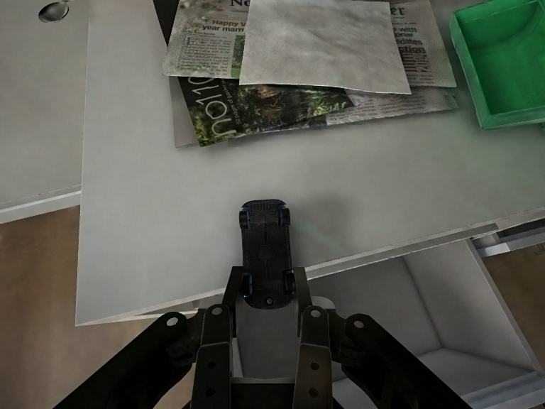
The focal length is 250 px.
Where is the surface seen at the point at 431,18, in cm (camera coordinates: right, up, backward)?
(17.4, 20.3, -26.9)

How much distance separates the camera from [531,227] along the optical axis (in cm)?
62.1

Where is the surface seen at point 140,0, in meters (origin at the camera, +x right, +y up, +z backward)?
(-0.162, 0.249, -0.301)

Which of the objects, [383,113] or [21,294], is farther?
[21,294]

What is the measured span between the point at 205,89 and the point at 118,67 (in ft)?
0.363

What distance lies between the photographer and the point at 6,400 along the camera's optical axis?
0.638 m

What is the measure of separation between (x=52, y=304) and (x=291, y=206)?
2.930 ft

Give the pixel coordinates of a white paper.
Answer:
(299, 33)

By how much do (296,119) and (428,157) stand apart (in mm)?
123

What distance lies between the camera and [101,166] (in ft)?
0.701

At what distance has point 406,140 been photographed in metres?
0.228

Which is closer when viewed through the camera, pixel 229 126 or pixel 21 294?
pixel 229 126

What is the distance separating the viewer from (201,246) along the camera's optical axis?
188 mm

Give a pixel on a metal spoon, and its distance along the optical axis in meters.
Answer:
(54, 11), 0.279 meters

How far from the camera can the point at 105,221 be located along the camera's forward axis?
19.5 centimetres

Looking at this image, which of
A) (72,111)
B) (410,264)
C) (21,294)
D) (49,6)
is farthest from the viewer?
(21,294)

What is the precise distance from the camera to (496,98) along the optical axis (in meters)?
0.242

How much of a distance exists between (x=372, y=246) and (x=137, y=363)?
16.4cm

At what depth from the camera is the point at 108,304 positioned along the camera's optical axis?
0.172 meters
